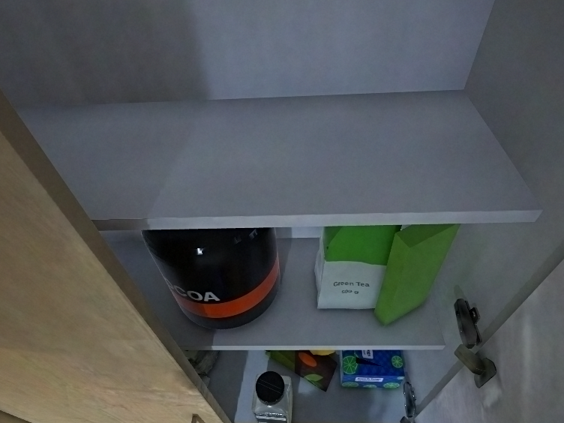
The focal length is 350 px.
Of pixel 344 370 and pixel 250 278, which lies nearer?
pixel 250 278

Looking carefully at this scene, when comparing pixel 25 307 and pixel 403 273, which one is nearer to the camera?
pixel 25 307

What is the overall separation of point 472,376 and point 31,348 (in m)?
0.554

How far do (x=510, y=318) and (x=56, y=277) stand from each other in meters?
0.446

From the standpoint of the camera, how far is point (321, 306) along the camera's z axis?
2.013ft

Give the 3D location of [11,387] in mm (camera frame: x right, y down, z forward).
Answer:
(-419, 273, 544)

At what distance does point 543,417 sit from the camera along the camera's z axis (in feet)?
1.065

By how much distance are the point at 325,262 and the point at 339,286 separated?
2.58 inches

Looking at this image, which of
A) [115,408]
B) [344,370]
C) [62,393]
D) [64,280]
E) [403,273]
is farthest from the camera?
[344,370]

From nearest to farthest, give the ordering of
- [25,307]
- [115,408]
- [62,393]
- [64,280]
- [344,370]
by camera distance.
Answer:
[64,280]
[25,307]
[62,393]
[115,408]
[344,370]

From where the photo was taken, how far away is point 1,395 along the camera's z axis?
0.580 metres

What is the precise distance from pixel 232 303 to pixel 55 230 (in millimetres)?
322

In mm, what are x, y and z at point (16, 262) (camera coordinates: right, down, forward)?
(-216, 42, 286)

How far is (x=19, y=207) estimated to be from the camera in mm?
236

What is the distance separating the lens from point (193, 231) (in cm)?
44.6

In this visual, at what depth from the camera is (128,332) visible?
38.4 cm

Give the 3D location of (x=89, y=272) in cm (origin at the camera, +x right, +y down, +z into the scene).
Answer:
(-16.2, 5.2, 29.5)

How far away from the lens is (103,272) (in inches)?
11.61

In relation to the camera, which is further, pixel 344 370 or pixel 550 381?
pixel 344 370

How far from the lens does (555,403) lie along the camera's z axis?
0.309 meters

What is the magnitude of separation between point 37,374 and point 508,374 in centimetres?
60.4

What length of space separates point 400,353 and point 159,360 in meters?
0.559

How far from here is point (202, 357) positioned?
84.2 cm
